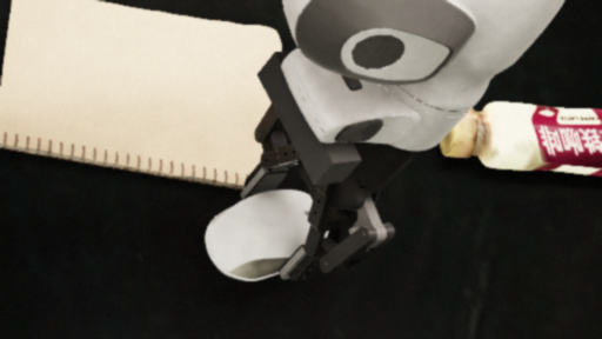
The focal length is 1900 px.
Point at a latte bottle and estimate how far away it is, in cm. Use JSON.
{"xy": [572, 150], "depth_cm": 151.8}
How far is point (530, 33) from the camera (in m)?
1.186
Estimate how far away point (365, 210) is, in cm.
130.8
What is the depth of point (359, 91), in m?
1.223
